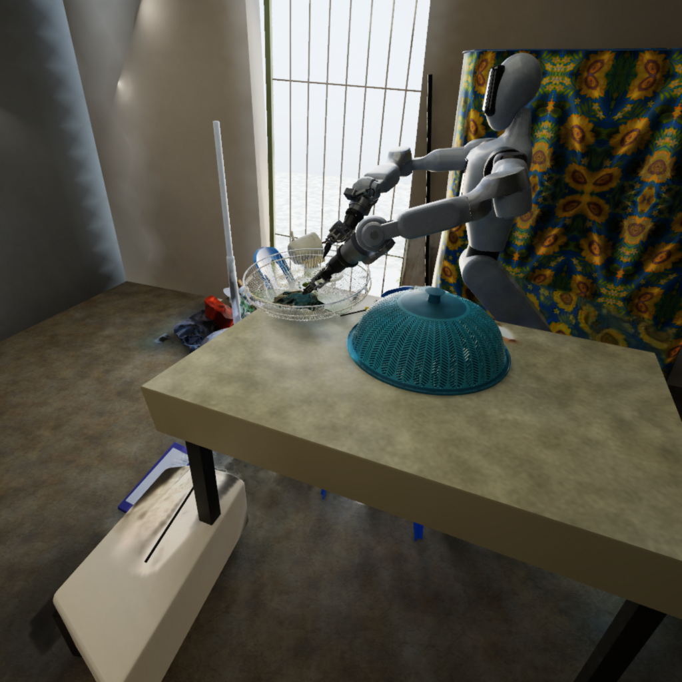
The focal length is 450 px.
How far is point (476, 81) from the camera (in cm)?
187.7
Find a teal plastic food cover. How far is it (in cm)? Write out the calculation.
Pixel: (415, 348)
Endpoints: (347, 341), (503, 341)
Apparent size = 503 - 347 = 156 px
Real size ~ 43.3 cm
Distance = focal length * real size / apparent size = 450 * 43.3 / 156 = 124.9 cm
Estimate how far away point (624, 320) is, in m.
2.00
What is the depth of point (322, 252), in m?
1.93
